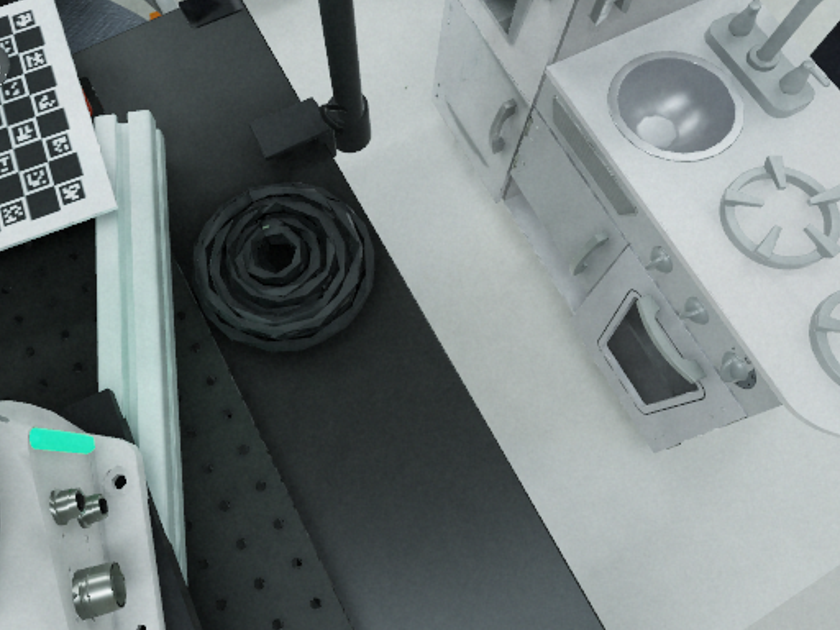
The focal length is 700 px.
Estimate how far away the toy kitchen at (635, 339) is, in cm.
95.2
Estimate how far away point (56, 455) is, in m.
0.345
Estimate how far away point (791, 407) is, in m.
0.751
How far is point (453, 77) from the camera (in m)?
1.211
